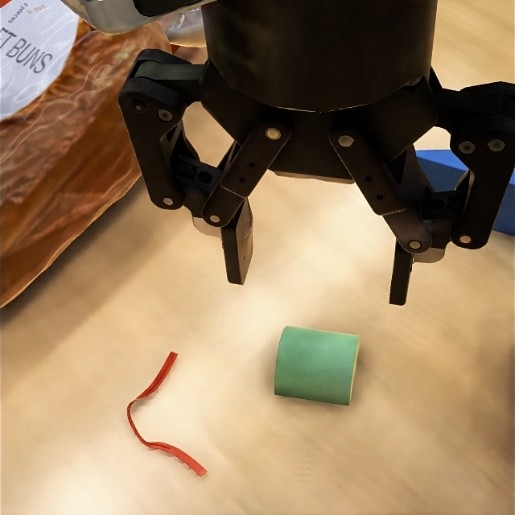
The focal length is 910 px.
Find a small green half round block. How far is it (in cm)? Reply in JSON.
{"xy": [311, 371], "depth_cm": 42.6}
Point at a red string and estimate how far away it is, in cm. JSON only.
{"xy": [183, 455], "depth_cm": 41.5}
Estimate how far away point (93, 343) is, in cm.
46.1
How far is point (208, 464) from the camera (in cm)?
41.4
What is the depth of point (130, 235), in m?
0.51
